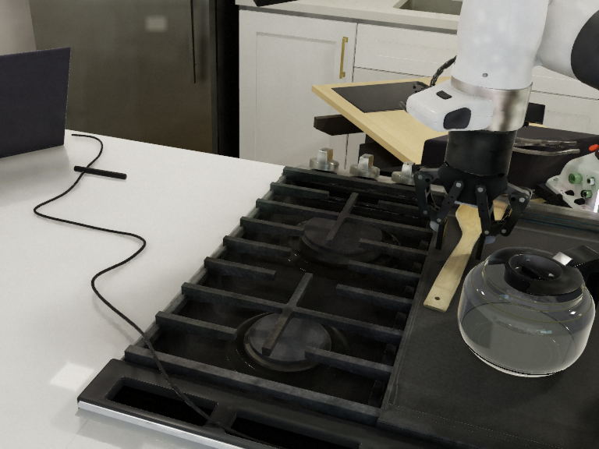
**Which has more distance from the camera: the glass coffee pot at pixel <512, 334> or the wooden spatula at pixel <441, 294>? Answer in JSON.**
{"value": "wooden spatula"}

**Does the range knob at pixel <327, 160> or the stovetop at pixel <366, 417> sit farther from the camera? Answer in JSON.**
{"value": "range knob"}

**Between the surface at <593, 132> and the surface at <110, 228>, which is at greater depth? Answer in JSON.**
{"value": "surface at <593, 132>"}

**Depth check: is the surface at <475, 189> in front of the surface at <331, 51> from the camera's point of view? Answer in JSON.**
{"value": true}

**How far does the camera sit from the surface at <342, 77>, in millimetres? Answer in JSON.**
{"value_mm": 2453}

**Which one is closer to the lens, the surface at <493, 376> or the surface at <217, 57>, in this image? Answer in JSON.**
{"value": "surface at <493, 376>"}

